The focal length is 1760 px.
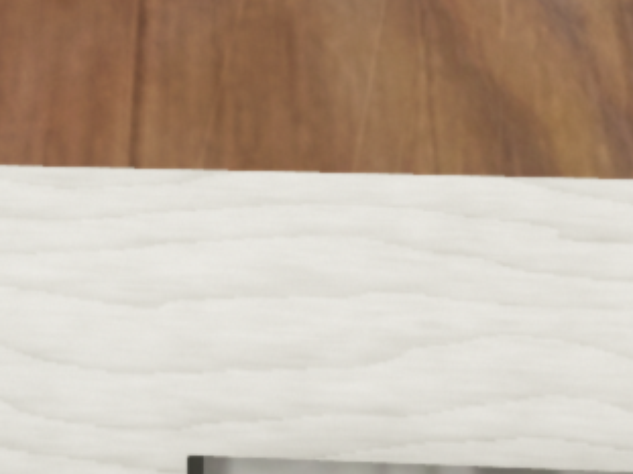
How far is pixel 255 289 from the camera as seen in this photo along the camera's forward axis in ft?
0.557

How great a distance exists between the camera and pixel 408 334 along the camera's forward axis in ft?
0.551

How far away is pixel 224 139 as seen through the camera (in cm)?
29.8

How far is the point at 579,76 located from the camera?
0.315 metres

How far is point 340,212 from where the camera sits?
17.7cm

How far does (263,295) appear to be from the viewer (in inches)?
6.67

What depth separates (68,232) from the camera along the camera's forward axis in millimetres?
172

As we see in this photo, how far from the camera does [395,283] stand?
0.172 m
